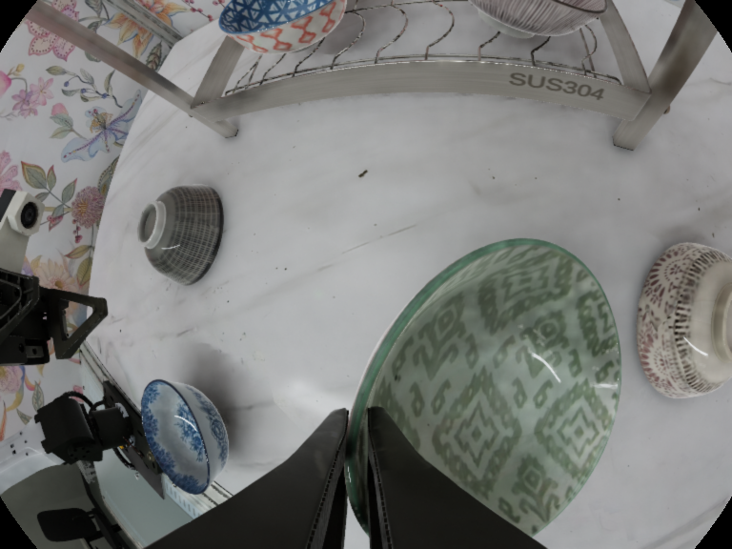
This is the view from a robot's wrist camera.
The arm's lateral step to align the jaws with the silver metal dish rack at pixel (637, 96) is 6 inches to the right.
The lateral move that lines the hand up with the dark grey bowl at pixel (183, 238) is 7 inches to the left.
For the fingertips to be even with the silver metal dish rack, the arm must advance 2 inches.
